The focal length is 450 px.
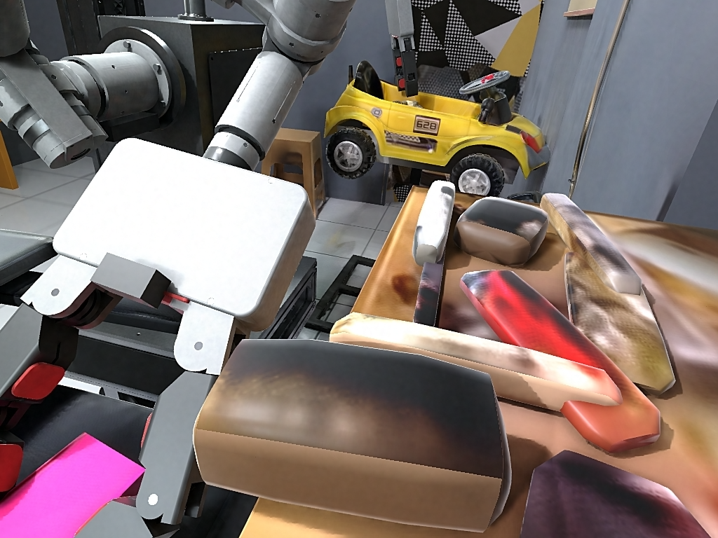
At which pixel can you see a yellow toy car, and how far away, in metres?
(394,134), 1.404 metres

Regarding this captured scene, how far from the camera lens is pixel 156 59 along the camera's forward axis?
2.390 feet

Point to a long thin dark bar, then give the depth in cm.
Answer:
(435, 276), 33.2 cm

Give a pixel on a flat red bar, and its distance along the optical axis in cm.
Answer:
(515,300), 29.1 cm

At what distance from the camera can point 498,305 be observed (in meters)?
0.286

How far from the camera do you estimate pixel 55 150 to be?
574 mm

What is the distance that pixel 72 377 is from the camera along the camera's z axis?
112.3cm

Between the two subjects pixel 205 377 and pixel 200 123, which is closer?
pixel 205 377

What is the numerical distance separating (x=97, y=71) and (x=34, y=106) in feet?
0.432

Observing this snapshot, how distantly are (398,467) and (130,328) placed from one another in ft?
3.381

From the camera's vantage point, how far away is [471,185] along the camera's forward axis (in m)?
1.366

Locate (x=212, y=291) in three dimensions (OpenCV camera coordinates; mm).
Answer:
(-104, 16, 318)

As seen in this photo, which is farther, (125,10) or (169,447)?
(125,10)

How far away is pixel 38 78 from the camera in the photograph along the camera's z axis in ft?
1.782

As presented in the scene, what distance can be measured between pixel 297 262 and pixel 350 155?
1.132 m

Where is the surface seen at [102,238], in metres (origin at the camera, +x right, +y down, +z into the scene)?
(-0.195, -0.023, 0.340)

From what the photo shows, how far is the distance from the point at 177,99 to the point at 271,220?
0.551 metres

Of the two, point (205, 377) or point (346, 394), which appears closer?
point (346, 394)

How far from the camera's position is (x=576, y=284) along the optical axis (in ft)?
1.060

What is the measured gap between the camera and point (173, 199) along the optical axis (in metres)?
0.349

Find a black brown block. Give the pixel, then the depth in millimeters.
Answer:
[373,403], 166 millimeters
